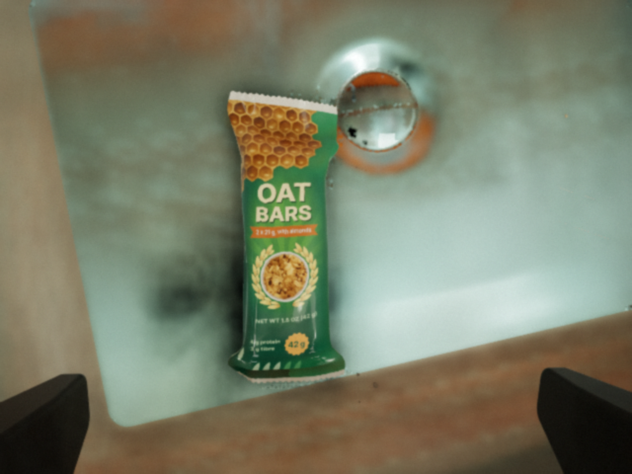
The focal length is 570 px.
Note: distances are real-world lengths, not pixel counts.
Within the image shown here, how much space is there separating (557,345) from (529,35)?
0.551ft

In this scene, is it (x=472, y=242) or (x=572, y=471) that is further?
(x=472, y=242)

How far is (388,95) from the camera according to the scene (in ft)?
1.011

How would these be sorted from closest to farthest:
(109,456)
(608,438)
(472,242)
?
(608,438)
(109,456)
(472,242)

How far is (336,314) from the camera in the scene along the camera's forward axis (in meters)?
0.294

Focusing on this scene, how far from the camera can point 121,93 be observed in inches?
11.10

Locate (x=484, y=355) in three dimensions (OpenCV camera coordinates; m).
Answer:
(0.089, 0.062, 0.303)

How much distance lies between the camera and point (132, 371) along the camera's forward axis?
0.280m

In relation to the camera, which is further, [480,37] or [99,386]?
[480,37]

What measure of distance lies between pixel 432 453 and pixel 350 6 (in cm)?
22.8

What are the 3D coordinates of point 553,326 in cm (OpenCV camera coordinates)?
(12.8, 4.8, 30.9)

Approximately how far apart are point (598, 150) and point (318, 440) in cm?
21.6

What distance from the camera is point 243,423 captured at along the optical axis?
28.5 centimetres

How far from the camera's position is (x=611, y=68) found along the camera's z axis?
12.45 inches

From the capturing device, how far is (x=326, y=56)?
0.298 meters

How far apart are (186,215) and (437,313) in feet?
0.455

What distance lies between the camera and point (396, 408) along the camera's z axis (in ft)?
0.955
